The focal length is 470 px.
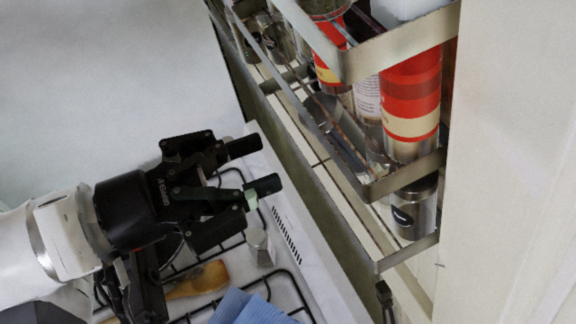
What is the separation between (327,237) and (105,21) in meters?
0.797

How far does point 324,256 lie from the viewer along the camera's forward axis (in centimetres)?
91.5

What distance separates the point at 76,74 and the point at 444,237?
2.834 feet

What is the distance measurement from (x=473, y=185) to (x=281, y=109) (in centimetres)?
67.5

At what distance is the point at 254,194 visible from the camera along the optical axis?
0.449 metres

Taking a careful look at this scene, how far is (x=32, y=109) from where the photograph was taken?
102.3 cm

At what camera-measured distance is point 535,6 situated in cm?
20.9

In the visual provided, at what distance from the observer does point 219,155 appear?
49.9 centimetres

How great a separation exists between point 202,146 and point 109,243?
142 millimetres

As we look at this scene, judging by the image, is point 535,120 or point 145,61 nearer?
point 535,120

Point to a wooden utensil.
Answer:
[205,283]

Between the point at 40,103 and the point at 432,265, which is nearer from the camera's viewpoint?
the point at 432,265

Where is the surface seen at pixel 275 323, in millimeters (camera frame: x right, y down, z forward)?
(-23, 306, 899)

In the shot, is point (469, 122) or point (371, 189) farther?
point (371, 189)

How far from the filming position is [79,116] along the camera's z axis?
108.0 cm

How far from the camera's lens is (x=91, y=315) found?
50.1cm

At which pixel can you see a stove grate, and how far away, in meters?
(310, 313), 0.951 meters

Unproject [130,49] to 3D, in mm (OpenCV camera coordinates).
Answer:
(-339, -241, 1020)

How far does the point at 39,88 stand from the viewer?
998 millimetres
